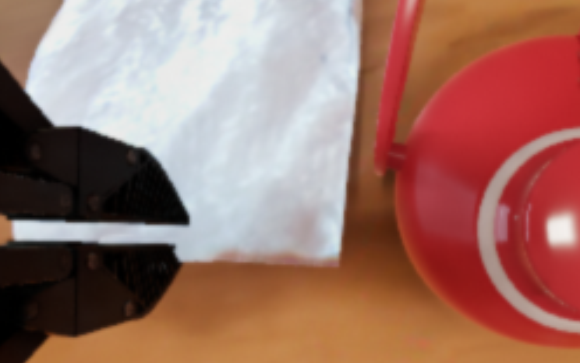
I want to know how far the red rounded container seen at (543,71) is from the camera. Use mm.
Somewhere near 172 millimetres.

What distance is point (272,240) from the camera at (mm)?
Maybe 189 millimetres.

At what distance from the camera does point (503,55) appear (mm)?
185 millimetres from the camera.

From where this photo was taken, how far away is point (459,286) (mm)?
Approximately 168 millimetres.

